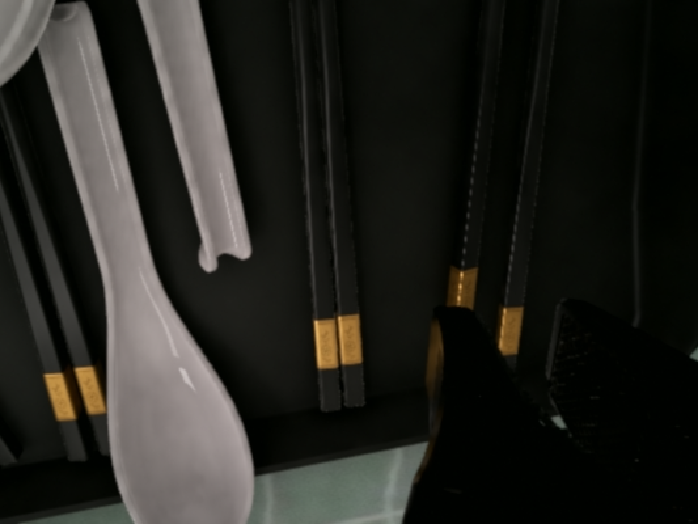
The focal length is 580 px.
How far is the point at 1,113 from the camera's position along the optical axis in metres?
0.142

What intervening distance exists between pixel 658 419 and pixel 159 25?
130 millimetres

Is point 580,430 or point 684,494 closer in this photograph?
point 684,494

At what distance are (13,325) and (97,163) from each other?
0.210 ft

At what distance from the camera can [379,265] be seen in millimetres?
178

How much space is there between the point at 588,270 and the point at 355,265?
76mm

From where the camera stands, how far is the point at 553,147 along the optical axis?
167mm

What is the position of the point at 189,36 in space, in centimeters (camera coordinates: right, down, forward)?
(-3.8, -5.4, 13.8)

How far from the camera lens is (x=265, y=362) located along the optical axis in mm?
190

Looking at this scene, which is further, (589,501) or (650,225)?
(650,225)

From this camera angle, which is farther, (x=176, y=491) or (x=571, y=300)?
(x=176, y=491)

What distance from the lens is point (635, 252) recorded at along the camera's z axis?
0.607 feet

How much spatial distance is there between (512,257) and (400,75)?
6.5cm

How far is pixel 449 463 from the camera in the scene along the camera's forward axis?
0.067 metres

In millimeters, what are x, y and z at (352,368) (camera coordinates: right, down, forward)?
(1, 34, 187)

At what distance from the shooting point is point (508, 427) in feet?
0.254

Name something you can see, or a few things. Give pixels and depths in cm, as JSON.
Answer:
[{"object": "white spoon", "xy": [197, 122], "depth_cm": 14.5}]

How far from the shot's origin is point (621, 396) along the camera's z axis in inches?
4.17
